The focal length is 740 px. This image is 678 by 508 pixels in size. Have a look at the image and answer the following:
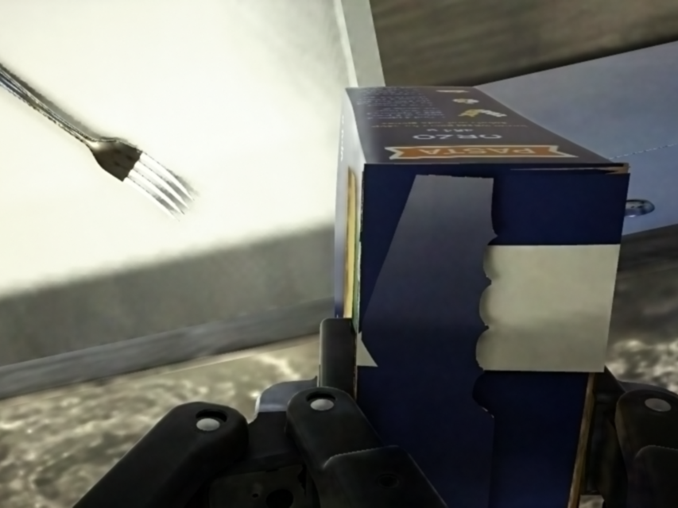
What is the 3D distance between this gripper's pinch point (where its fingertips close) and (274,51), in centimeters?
29.3

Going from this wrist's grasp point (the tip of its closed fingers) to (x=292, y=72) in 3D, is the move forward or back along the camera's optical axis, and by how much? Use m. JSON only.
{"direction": "forward", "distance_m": 0.254}

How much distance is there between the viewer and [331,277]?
463 millimetres

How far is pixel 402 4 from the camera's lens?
3.540 feet

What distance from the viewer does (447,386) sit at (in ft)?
0.418

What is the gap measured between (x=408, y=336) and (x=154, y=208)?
34.7cm

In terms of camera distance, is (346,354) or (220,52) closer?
(346,354)

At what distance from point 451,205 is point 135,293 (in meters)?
0.375

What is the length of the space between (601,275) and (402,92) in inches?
4.13

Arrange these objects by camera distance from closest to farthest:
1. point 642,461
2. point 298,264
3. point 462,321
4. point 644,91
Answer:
point 642,461 → point 462,321 → point 298,264 → point 644,91

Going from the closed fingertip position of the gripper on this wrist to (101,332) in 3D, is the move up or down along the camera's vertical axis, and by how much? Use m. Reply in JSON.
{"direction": "down", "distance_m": 0.027}

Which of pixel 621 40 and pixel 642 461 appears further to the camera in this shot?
pixel 621 40

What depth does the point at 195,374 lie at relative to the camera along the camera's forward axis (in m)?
0.287

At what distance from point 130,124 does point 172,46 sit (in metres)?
0.052

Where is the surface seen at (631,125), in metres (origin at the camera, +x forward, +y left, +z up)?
(0.565, -0.221, 0.097)

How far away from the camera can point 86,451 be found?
295 millimetres

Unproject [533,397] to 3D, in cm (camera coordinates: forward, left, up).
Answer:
(13.2, -3.5, -2.5)

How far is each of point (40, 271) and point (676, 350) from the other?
14.10 inches

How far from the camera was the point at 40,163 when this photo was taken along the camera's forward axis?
0.436 metres

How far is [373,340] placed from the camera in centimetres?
12.6

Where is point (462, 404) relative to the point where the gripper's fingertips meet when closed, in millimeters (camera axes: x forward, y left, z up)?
(-44, 2, -3)

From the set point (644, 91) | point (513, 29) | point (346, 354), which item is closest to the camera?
point (346, 354)

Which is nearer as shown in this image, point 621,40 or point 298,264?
point 298,264

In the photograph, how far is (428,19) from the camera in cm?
108.7

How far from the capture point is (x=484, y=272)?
120 millimetres

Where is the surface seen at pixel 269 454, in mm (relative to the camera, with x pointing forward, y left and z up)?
(117, 11, -32)

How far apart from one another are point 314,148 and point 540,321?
1.071 ft
